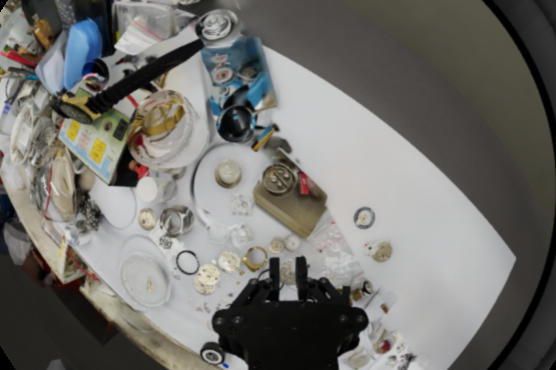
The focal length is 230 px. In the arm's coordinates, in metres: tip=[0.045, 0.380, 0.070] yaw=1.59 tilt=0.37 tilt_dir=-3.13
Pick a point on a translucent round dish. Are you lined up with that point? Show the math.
Translucent round dish: pixel (133, 268)
Going straight down, the gripper lands at: (284, 246)
Offset right in the image ≈ -0.192 m
Offset up in the image ≈ -0.043 m
Image right, in the arm's axes = (cos(yaw), sin(yaw)) = (cos(1.59), sin(1.59)) = (-0.019, 1.000)
Image up, in the arm's axes = (-sin(yaw), cos(yaw)) = (-1.000, -0.019)
Move = offset right × image right + offset up × image up = -0.192 × (-0.019, 1.000) + (-0.043) × (-1.000, -0.019) = (0.047, -0.191) m
Goal = tip + move = (0.045, 0.380) + (0.047, -0.191) = (0.092, 0.189) m
Distance to move = √(0.047² + (-0.191)²) = 0.197 m
Lined up (within 0.02 m)? 0.197 ≥ 0.02, so no
